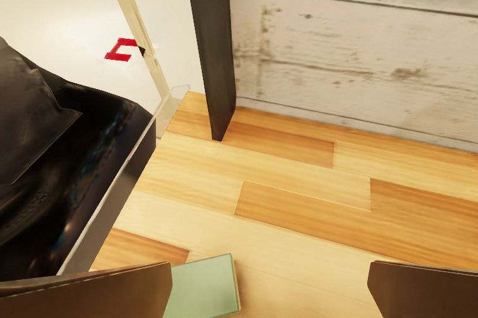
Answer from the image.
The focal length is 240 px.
Figure out whether the surface at <431, 152> lies left or right of the hand.
=> Right
Is the surface at <262, 274> inside 20cm of the manipulator's finger tips? Return a boolean.
=> True
Given the gripper's current pointing direction, how far ahead of the fingertips is the surface at <431, 152>? Report lengths in cm.
=> Approx. 13cm
